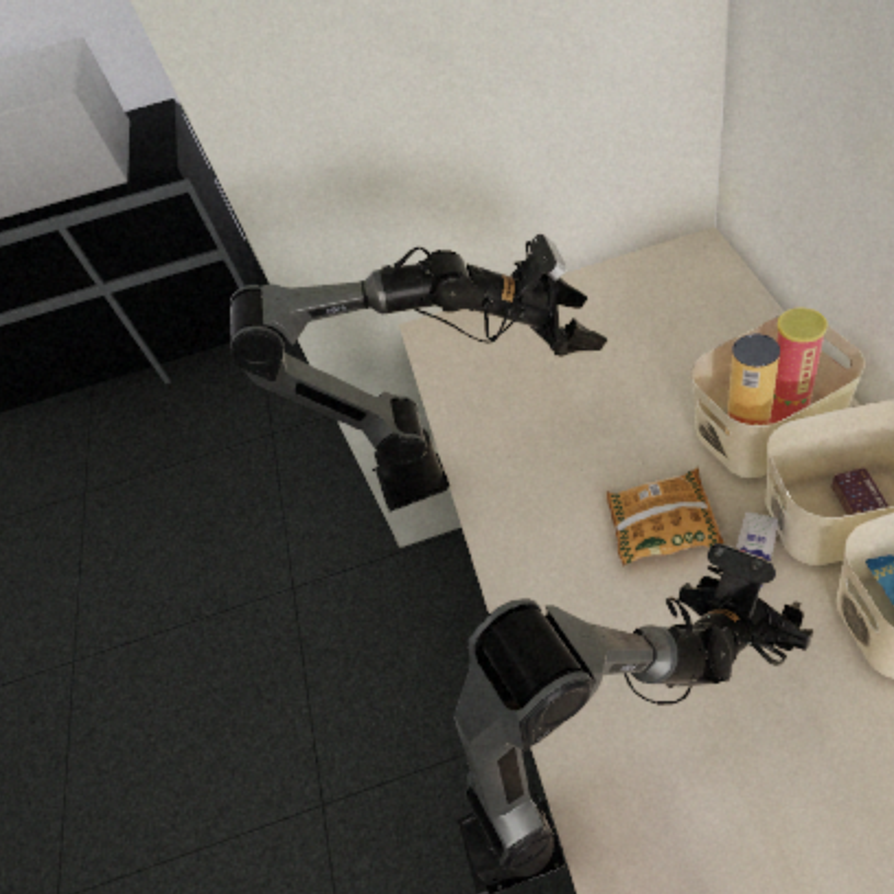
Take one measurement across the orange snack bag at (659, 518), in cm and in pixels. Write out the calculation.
Real span ≈ 15.1 cm
Endpoints: (613, 531), (709, 505)
Span in the image = √((709 - 613)² + (531 - 505)²) = 99 px
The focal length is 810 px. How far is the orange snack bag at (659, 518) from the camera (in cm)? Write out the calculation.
Distance = focal length · real span / span in the image = 810 · 15.1 / 99 = 123.5 cm
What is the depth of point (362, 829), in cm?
177.0
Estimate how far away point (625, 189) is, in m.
1.562
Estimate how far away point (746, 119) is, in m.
1.418
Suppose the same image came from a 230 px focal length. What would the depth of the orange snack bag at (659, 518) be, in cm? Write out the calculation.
Distance = focal length · real span / span in the image = 230 · 15.1 / 99 = 35.1 cm
